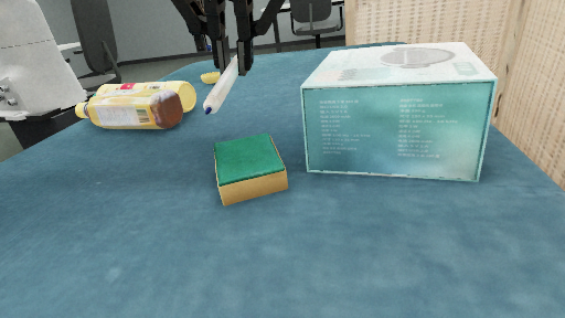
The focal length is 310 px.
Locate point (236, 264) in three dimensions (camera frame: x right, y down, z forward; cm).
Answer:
(-3.4, 7.7, 23.0)

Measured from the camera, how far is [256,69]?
0.831 metres

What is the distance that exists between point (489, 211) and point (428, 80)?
0.372ft

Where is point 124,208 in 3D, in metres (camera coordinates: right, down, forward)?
(-0.160, 0.050, 0.316)

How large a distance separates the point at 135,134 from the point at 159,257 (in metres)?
0.318

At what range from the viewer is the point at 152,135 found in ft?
1.611

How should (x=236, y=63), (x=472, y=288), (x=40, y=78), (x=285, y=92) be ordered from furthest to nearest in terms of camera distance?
(x=40, y=78)
(x=285, y=92)
(x=236, y=63)
(x=472, y=288)

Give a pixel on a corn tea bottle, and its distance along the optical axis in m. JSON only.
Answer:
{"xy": [128, 106], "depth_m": 0.491}

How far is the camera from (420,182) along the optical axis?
11.36 inches

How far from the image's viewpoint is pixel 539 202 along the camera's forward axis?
0.245 metres

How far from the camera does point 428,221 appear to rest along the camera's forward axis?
9.56 inches

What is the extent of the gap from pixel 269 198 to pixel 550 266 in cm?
20.8

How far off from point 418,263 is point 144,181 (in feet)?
0.970

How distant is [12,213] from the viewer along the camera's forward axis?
33.6 cm

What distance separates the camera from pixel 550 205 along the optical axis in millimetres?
240

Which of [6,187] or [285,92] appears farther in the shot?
[285,92]

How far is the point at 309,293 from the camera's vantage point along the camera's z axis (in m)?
0.200

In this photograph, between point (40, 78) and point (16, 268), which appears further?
point (40, 78)
